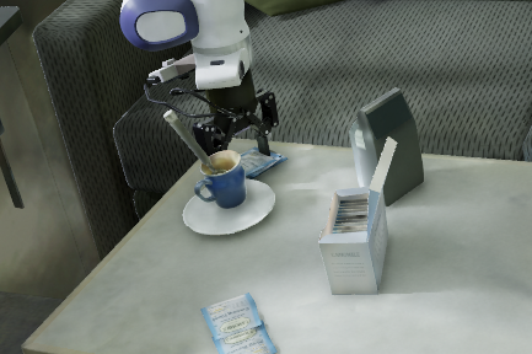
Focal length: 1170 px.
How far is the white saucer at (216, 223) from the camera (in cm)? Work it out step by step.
Physical size ≈ 14.1 cm
Opposite edges: (184, 223), (275, 195)
Size in the image = √((275 − 184)² + (223 − 195)²) = 95 px
Depth = focal length × physical size / size in the image = 1170 × 14.1 / 95 = 173.7 cm
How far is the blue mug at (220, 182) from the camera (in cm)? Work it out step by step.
Physical size ≈ 8.5 cm
Opposite edges: (220, 151), (220, 207)
Size in the image = 207 − 151 = 56 px
Depth = focal length × physical size / size in the image = 1170 × 8.5 / 56 = 177.6 cm
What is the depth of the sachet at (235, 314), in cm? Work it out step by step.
Physical size ≈ 6.7 cm
Opposite edges: (207, 324), (256, 308)
Size in the image = √((256 − 207)² + (324 − 308)²) = 52 px
Depth = focal length × physical size / size in the image = 1170 × 6.7 / 52 = 150.8 cm
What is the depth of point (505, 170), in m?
1.733
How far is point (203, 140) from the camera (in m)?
1.773
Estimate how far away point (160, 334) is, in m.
1.534
